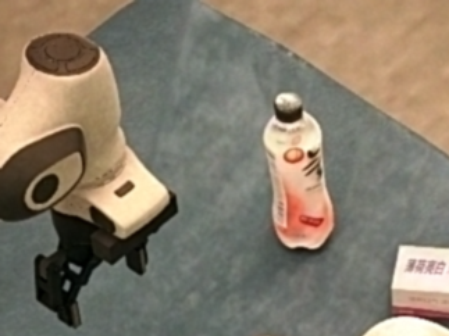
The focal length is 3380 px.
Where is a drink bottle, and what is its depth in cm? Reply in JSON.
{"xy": [288, 146], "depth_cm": 364.2}
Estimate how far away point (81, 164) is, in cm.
312.0
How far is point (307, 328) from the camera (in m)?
3.706
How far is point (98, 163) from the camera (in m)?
3.165
